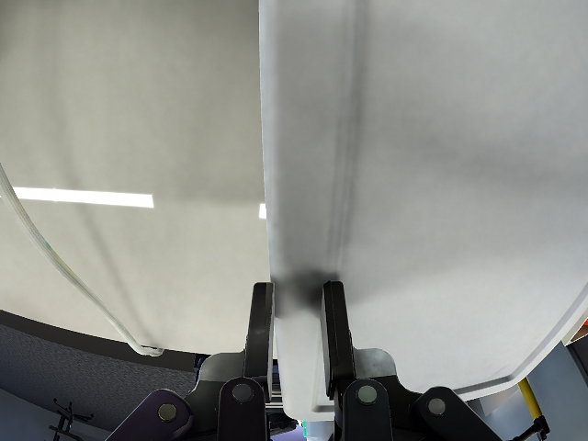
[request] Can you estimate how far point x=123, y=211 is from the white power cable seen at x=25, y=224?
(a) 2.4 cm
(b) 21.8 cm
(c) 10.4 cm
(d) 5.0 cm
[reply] (c) 10.4 cm
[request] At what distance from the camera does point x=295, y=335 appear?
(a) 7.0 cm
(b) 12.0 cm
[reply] (b) 12.0 cm
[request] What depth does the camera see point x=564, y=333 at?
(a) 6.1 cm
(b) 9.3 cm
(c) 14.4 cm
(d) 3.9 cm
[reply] (c) 14.4 cm
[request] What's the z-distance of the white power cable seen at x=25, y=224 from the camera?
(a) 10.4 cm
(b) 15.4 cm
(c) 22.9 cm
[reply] (b) 15.4 cm
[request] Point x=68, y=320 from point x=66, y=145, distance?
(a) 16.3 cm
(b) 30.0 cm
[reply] (b) 30.0 cm
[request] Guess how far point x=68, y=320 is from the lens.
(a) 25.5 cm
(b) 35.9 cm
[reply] (b) 35.9 cm
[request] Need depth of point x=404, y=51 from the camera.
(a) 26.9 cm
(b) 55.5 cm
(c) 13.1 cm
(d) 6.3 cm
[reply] (d) 6.3 cm
